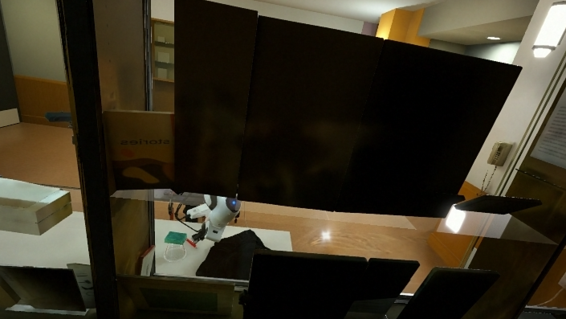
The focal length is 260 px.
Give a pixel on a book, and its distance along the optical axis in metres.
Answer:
(144, 136), 0.552 metres

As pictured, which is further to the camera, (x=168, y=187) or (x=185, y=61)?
(x=168, y=187)

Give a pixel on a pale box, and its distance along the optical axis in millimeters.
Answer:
[30,218], 535 millimeters

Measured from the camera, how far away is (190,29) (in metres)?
0.471

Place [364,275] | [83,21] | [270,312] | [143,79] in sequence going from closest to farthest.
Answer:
[83,21] → [143,79] → [364,275] → [270,312]

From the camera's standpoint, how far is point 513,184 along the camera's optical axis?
83.1cm

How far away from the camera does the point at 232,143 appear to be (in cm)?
56.9

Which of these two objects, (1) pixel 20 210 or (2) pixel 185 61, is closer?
(2) pixel 185 61

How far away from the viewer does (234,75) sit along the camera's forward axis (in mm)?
509

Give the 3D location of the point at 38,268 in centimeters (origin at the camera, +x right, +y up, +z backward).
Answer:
(-58.4, -26.1, -61.6)

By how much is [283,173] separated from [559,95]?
81.0cm

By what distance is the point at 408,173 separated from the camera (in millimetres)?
642

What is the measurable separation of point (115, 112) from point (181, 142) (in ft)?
0.445

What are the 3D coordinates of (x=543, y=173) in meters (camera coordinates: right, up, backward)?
(0.741, -0.039, -0.752)

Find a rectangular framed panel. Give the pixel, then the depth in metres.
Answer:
[222, 292], 0.704 metres

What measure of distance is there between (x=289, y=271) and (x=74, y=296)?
1.949ft

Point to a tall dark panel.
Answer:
(198, 93)

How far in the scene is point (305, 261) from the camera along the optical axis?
662 mm

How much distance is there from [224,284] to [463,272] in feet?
2.157

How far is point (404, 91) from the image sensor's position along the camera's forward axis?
0.550 metres

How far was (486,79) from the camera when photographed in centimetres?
56.5
